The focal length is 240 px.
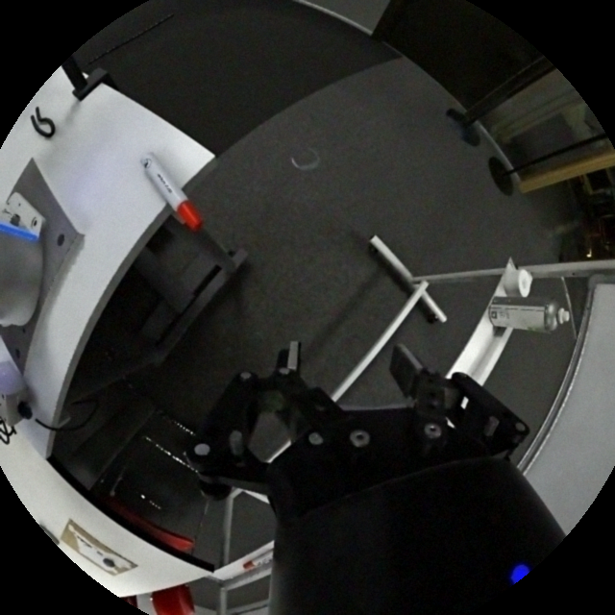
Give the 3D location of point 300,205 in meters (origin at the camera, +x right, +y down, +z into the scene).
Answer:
(-0.032, -0.448, 0.979)

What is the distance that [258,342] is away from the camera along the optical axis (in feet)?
3.211

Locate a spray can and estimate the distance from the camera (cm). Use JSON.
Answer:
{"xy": [519, 309], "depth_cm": 32.7}

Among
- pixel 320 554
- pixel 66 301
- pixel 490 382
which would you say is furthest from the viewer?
pixel 490 382

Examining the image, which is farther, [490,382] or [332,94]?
[490,382]

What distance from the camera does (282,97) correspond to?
925 millimetres

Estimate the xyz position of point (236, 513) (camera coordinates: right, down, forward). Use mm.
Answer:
(-419, 1221, 995)

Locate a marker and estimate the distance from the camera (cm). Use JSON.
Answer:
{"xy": [157, 167], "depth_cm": 18.9}

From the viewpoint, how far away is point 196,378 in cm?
93.6

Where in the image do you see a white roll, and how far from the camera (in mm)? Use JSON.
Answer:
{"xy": [519, 278], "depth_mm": 371}

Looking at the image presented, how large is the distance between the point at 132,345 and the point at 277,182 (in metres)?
0.991

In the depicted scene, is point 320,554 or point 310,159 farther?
point 310,159

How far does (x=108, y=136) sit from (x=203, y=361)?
0.906 metres

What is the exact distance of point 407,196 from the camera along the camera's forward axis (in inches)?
42.21

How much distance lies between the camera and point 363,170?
102.3 cm

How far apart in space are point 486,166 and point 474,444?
2021 millimetres

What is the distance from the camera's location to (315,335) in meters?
1.020

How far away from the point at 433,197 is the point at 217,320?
1.279 meters

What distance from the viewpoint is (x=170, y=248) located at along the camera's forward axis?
0.888m

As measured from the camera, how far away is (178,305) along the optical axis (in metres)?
0.780
